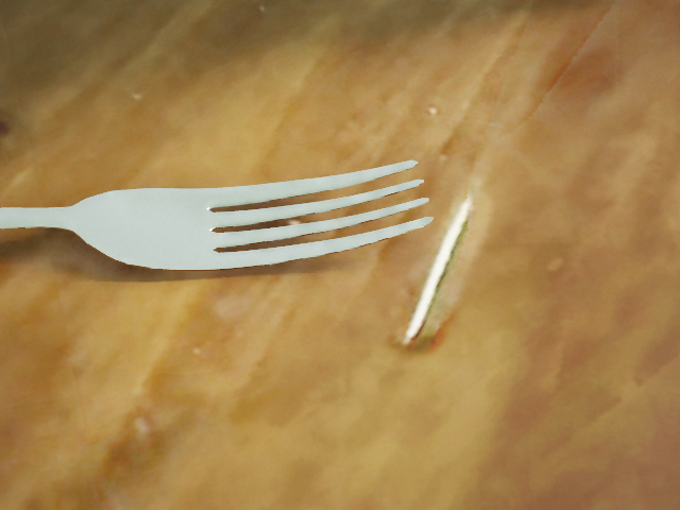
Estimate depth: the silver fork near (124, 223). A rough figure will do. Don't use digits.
thirty-three centimetres
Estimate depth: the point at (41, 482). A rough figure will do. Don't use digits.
twenty-nine centimetres
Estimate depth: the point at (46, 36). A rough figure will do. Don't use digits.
thirty-eight centimetres
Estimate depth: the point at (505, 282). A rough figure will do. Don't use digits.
thirty-three centimetres
